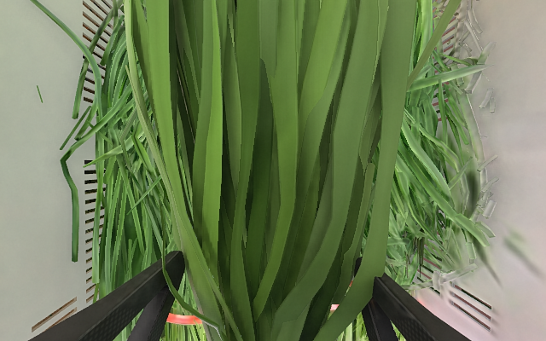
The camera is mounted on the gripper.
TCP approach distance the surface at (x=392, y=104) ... 20 millimeters
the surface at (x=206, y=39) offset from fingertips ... left 24 millimeters; up 101 millimeters; forward 16 millimeters
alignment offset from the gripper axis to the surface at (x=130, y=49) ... left 61 millimeters; up 100 millimeters
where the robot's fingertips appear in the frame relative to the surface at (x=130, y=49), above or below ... below
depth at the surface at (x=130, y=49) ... 77 millimeters
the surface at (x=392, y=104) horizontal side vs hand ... right
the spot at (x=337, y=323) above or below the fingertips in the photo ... below
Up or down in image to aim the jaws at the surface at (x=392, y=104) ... up
